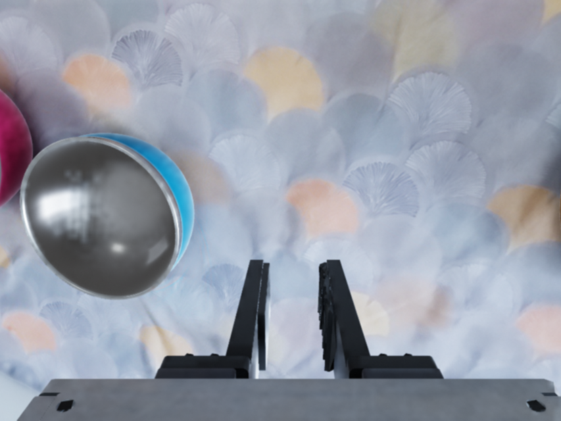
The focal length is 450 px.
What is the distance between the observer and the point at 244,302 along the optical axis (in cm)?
17.8

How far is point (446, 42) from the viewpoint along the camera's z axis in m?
0.291

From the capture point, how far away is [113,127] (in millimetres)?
362

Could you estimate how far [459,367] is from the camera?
1.201 feet

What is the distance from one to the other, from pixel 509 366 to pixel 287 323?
0.183m

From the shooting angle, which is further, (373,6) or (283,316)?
(283,316)

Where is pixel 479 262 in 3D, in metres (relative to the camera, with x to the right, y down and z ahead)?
(0.149, 0.039, 0.334)

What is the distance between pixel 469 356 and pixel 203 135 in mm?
277

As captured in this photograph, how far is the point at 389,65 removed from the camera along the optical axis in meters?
0.303

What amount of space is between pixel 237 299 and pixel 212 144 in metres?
0.135

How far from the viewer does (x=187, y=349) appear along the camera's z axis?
426mm

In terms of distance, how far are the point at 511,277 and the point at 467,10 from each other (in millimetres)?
192

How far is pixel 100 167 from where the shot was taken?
0.362m

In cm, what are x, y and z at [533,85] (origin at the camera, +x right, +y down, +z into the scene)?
(16.7, -8.2, 29.2)

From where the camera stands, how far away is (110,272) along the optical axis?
0.364 metres

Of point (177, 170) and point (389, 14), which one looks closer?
point (389, 14)

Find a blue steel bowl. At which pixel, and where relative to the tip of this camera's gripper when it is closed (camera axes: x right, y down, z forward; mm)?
(96,231), offset (-161, -20, 157)

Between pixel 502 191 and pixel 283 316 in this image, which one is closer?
pixel 502 191
